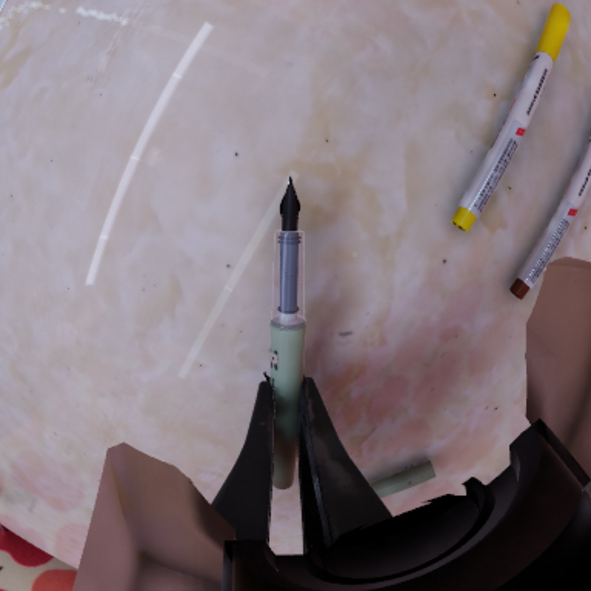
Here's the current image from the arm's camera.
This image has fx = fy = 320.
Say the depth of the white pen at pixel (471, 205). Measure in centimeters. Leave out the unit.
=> 10.3
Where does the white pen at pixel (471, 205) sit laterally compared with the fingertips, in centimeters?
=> 7.3 to the right
